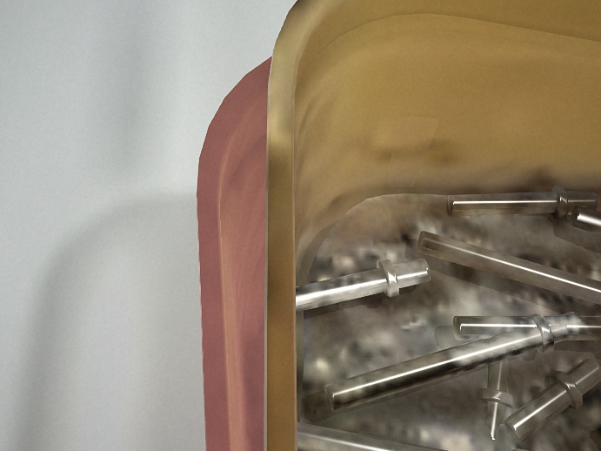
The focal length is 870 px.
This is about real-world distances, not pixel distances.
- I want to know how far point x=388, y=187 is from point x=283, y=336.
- About 85 mm
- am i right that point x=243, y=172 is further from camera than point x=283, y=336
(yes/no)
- Yes
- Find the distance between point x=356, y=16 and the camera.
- About 136 mm
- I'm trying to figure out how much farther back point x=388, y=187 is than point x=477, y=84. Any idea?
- About 25 mm
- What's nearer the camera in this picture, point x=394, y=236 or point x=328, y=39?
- Point x=328, y=39
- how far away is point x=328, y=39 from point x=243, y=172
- About 29 mm
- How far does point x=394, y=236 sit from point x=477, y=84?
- About 33 mm
